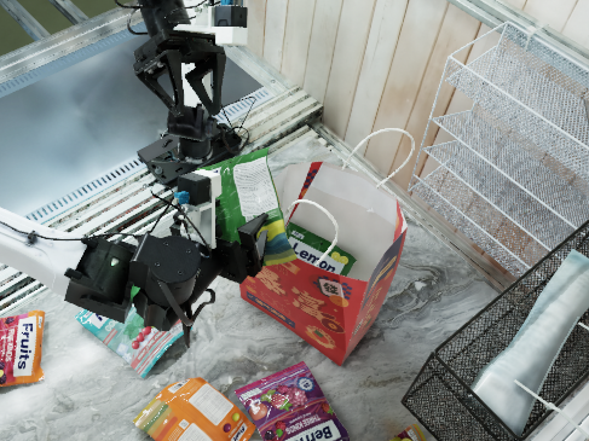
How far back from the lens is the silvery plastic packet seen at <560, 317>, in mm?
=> 706
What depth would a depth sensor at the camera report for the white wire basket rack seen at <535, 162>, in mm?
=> 1012
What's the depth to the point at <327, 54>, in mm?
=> 1317
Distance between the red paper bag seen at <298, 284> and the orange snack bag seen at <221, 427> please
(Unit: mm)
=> 249
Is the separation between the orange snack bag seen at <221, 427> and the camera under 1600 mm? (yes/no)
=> Yes
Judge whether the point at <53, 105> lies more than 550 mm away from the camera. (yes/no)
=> Yes
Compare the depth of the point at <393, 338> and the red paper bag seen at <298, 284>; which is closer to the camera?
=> red paper bag seen at <298, 284>
